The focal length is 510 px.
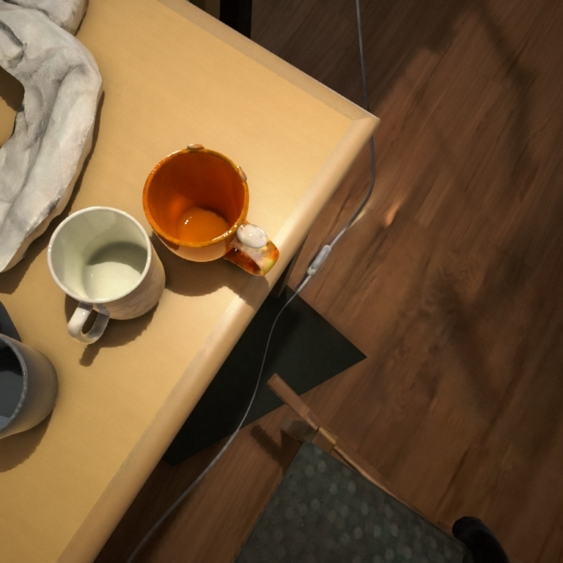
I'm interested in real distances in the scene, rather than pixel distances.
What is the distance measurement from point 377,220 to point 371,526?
32.08 inches

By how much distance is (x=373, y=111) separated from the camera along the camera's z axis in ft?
4.69

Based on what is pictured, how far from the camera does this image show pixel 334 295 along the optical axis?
1.30 meters

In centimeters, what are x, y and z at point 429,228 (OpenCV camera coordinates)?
(39.7, -14.2, 136.5)

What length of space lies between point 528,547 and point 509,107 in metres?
1.17

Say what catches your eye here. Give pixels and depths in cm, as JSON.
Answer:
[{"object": "orange mug", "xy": [181, 195], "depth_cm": 47.8}]

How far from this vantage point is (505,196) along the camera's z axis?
140.6 centimetres

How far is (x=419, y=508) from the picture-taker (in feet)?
3.95

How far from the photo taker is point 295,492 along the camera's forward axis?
29.28 inches

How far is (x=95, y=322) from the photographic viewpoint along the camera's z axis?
0.46m

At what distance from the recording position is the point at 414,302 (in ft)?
4.32

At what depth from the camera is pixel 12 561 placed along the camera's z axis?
0.43 metres

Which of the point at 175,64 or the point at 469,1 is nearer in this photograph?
the point at 175,64

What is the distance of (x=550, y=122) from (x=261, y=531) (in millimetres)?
1366

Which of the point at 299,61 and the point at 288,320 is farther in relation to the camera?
the point at 299,61

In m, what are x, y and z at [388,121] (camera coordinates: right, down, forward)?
(0.298, -0.448, 1.426)

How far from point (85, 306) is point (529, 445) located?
3.981 ft

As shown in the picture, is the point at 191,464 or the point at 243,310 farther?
the point at 191,464
